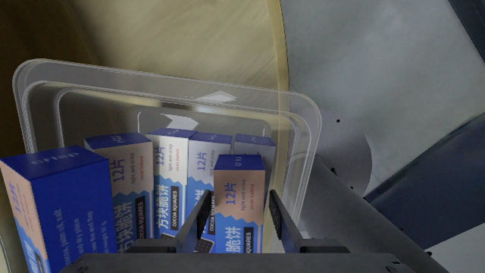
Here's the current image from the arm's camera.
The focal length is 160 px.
Input: What horizontal-and-vertical displacement aligns the gripper with the surface at (x=196, y=150)? Answer in centimetres. Round it.
Output: 6 to the left, then 5 up
Input: Report the depth value at the surface at (x=260, y=151). Answer in centimetres. Round it. Digits only.
Output: 21
Input: lateral/vertical alignment correction for the surface at (x=221, y=158)
Answer in centimetres. Round it.
Output: 2 to the left, then 4 up
Input: Should the jaws be shifted right to match up with the surface at (x=260, y=151)? Return a boolean.
Output: true
Input: How much does the wrist need to advance for the fingertips to be even with the surface at (x=196, y=150)? Answer in centimetres. Round it. Digits only.
Output: 3
